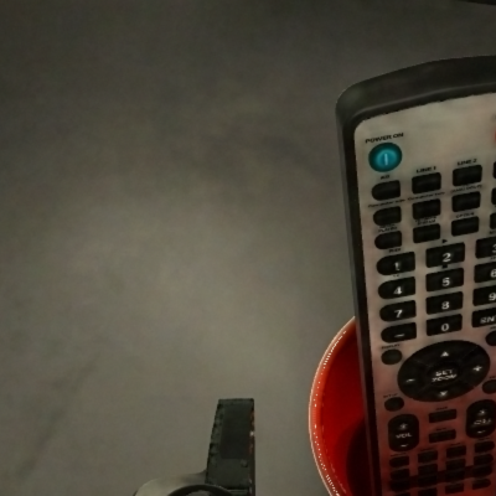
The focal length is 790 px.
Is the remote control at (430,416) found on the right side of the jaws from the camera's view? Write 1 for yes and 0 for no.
1

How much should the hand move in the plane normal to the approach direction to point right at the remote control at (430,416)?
Right by 2.7 cm and down by 4.2 cm

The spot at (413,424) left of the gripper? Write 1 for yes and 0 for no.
0

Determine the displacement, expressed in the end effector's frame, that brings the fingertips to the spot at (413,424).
Right by 2.1 cm, down by 4.6 cm and forward by 9.7 cm

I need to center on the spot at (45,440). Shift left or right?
Left

